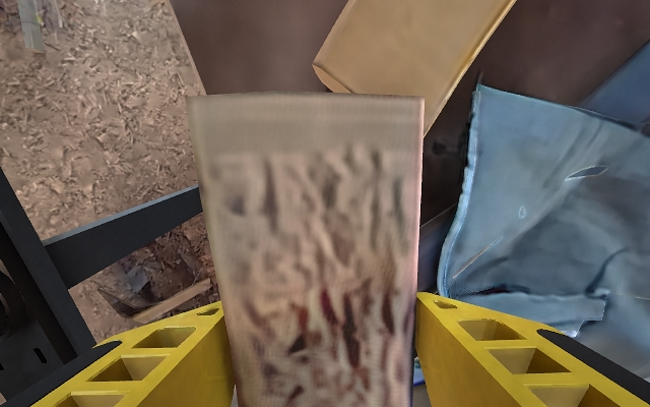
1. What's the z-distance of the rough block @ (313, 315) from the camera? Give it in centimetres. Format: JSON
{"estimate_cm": 7.5}
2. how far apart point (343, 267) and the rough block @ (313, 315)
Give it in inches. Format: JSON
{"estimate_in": 0.7}
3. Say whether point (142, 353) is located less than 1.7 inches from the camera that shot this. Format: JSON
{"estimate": false}
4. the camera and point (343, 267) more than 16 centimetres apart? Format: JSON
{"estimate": false}
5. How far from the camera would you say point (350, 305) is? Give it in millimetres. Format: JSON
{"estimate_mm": 76}
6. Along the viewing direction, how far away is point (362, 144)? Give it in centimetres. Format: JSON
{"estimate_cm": 6.3}
